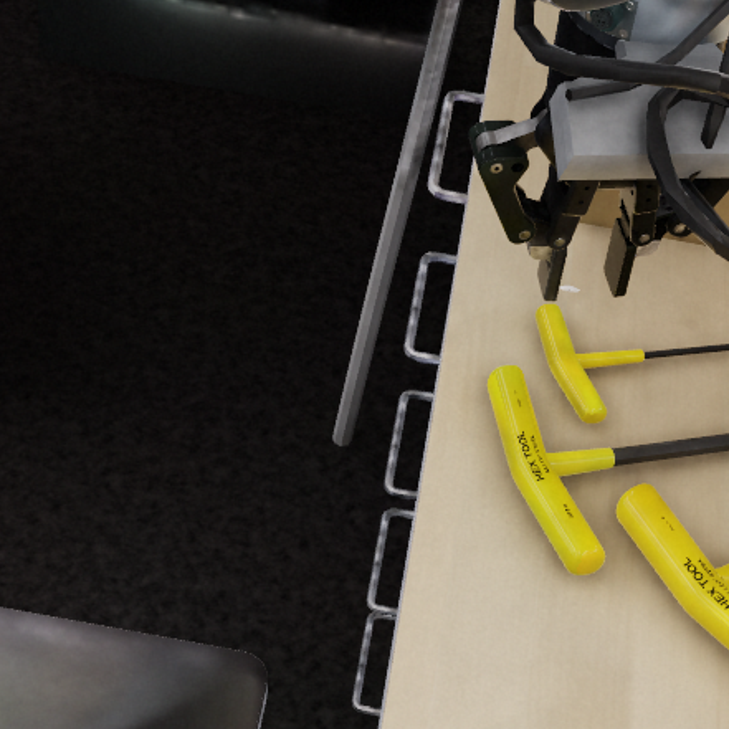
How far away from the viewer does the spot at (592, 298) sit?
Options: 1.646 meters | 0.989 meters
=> 0.989 meters
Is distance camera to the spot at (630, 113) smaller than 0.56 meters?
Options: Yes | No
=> No
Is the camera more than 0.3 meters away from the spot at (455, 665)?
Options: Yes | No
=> Yes
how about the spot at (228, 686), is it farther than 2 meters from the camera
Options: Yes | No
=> No
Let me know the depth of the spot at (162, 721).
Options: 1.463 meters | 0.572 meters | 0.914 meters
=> 0.914 meters
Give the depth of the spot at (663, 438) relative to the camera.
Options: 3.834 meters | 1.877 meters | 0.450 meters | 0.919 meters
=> 0.919 meters
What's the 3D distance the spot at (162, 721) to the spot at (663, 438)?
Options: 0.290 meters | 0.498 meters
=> 0.290 meters
